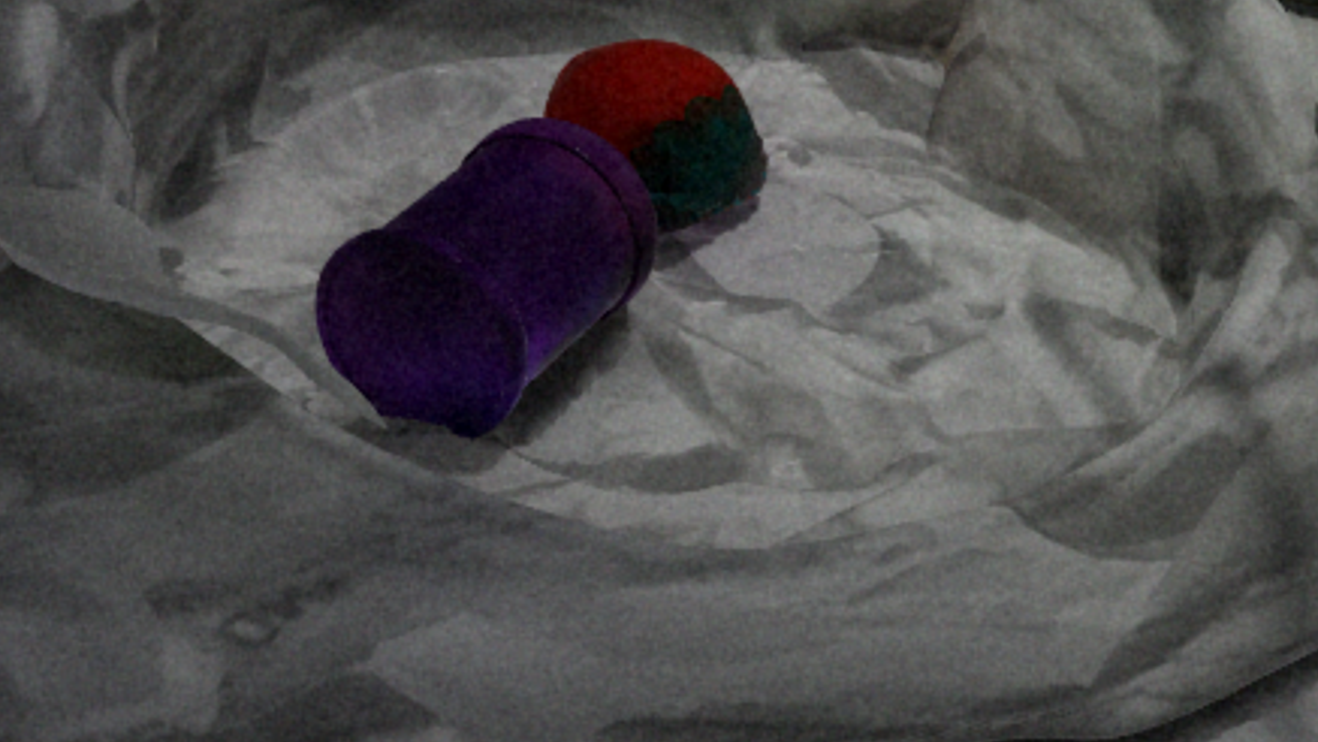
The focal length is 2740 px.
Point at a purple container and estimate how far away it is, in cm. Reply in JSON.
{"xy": [496, 260], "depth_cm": 53.0}
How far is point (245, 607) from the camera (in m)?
0.460
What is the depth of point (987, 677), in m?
0.478
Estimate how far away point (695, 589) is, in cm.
47.3
